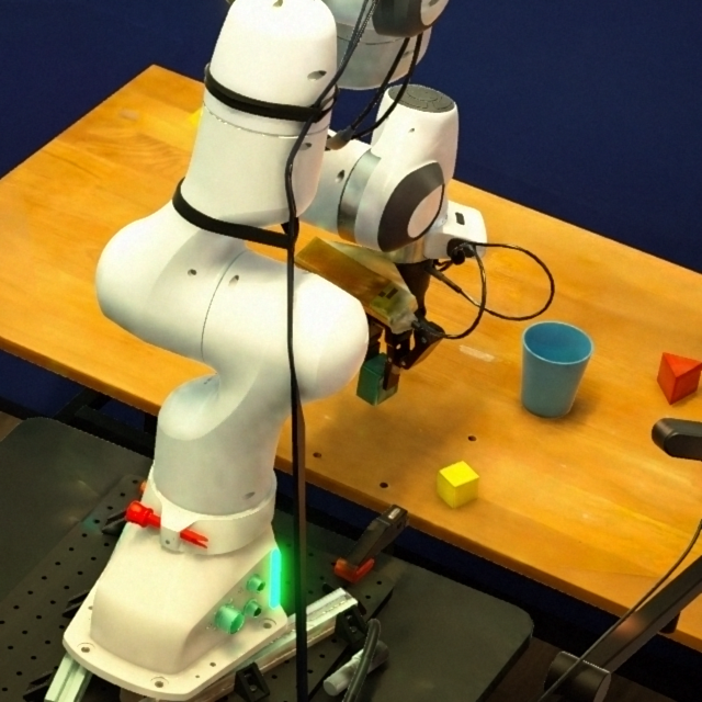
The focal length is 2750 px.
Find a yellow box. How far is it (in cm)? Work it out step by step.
Pixel: (464, 484)
Opposite edges: (437, 493), (478, 476)
Apparent size = sqrt((478 - 437)**2 + (493 - 476)**2) = 44 px
Real size ~ 4.7 cm
Distance = focal length * real size / apparent size = 2750 * 4.7 / 44 = 293.8 cm
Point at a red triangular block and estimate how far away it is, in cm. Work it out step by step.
Pixel: (687, 377)
Opposite edges: (672, 404), (683, 356)
Apparent size = sqrt((683 - 672)**2 + (404 - 356)**2) = 49 px
Real size ~ 5.5 cm
Distance = focal length * real size / apparent size = 2750 * 5.5 / 49 = 308.7 cm
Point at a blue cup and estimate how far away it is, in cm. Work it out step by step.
Pixel: (564, 351)
Opposite edges: (554, 418), (558, 322)
Apparent size = sqrt((558 - 554)**2 + (418 - 322)**2) = 96 px
Real size ~ 10.5 cm
Distance = focal length * real size / apparent size = 2750 * 10.5 / 96 = 300.8 cm
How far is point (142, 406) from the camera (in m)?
2.96
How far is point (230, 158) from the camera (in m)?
2.33
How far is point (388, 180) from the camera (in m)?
2.67
